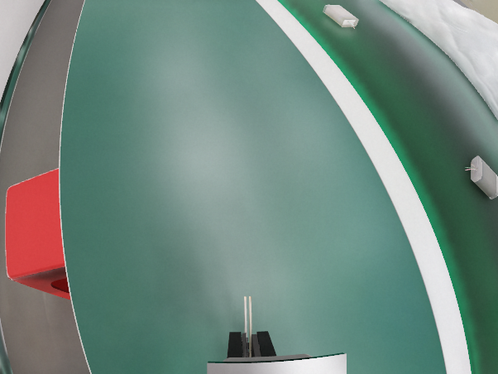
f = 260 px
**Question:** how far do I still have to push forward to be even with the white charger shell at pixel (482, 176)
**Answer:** Around 9.8 cm.

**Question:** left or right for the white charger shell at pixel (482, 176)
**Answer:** Right.

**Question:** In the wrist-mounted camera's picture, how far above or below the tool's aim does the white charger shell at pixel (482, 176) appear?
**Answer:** Up 12.1 cm.

